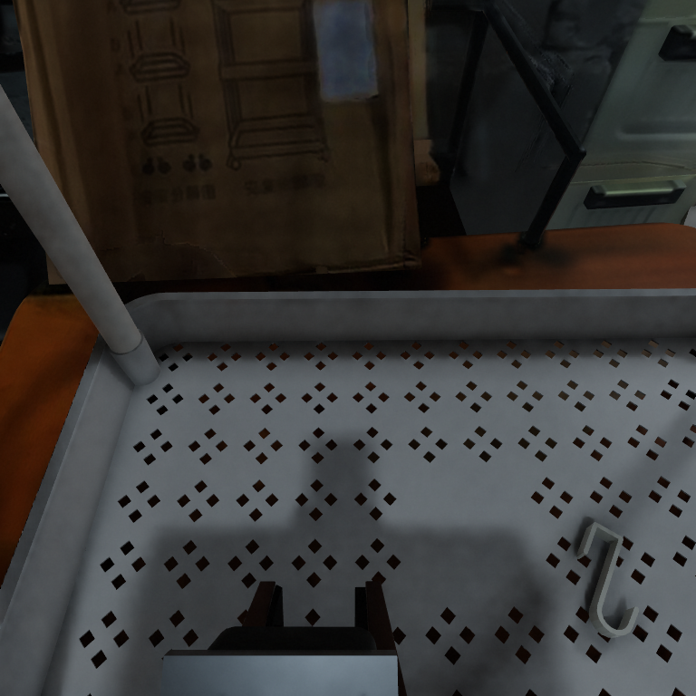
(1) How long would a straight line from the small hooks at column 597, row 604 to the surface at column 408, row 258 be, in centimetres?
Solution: 21.9cm
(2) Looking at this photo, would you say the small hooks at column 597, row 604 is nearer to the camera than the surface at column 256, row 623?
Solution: nope
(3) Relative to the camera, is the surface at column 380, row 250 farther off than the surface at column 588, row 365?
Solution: yep
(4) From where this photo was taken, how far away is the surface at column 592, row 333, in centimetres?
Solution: 28.2cm
